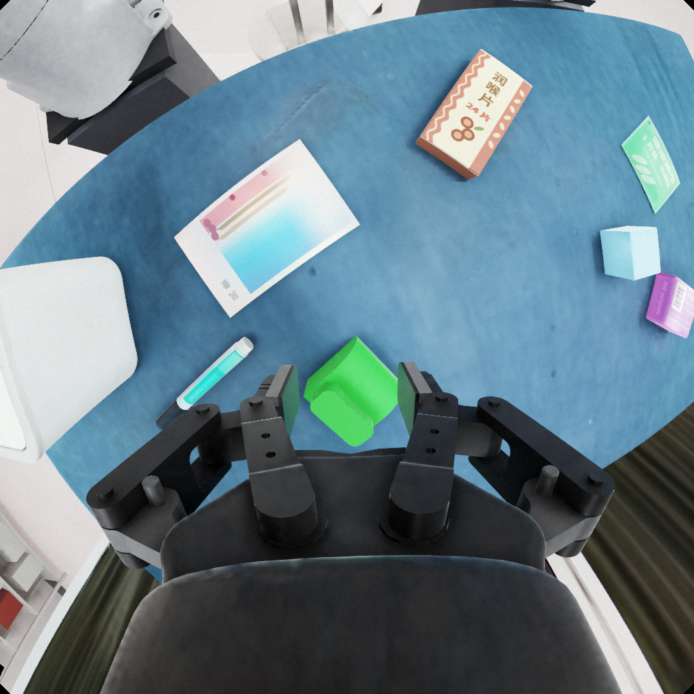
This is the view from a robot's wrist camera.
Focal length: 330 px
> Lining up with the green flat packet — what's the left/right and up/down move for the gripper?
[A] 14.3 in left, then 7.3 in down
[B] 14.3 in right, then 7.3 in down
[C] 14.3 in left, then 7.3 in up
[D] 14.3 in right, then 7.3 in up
D
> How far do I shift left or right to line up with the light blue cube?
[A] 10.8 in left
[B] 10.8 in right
B
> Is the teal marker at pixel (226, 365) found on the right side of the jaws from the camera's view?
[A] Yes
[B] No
B
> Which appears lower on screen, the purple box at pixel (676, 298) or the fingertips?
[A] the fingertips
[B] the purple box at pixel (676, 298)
A
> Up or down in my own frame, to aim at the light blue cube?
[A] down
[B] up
B
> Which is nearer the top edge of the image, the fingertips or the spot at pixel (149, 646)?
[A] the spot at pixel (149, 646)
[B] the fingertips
B
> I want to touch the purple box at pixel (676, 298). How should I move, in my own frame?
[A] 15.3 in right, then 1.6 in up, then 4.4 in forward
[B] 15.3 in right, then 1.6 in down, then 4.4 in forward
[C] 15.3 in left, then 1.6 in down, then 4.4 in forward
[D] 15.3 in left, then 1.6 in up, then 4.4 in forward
A
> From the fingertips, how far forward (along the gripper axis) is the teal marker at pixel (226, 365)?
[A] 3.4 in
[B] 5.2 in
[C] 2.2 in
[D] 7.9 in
B
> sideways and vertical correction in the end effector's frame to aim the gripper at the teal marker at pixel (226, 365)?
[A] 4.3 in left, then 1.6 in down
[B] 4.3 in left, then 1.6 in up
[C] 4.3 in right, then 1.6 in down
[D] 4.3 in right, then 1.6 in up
A
